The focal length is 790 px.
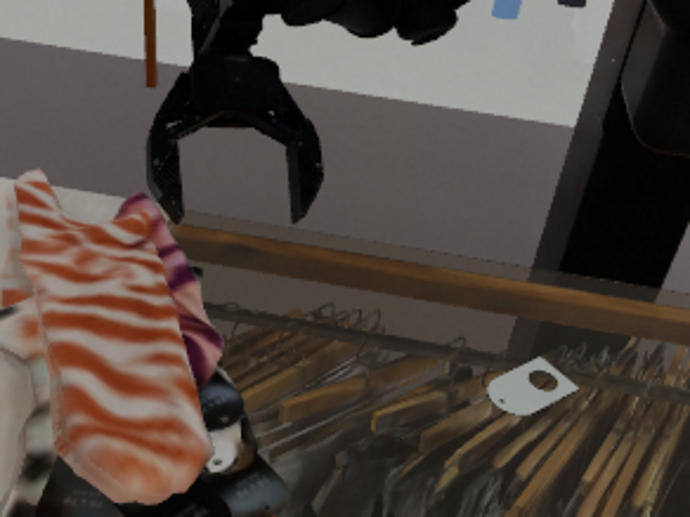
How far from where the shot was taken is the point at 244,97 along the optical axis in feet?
2.216

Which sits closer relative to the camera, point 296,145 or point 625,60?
point 296,145

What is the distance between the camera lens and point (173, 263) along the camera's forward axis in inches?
32.46

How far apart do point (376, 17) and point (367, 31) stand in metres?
0.038

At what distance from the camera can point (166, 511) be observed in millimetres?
549

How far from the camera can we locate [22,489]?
1.918ft

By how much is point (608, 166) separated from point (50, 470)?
0.791 meters

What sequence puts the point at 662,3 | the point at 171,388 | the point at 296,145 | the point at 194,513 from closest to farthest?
the point at 194,513 < the point at 171,388 < the point at 296,145 < the point at 662,3

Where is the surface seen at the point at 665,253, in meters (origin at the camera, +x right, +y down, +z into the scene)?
(0.444, -0.007, 1.129)

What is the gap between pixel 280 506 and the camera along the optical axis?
2.019ft

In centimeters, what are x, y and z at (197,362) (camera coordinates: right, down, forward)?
(-13.0, 9.0, 67.9)

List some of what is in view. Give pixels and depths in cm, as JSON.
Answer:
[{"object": "white tag", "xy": [521, 395], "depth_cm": 75.5}]

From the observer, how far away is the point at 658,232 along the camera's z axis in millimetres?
1111

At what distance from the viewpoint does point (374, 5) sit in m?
0.865

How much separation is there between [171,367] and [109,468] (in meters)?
0.111

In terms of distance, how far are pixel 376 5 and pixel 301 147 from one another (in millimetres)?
259

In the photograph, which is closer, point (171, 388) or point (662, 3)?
point (171, 388)

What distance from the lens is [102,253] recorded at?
0.816 meters
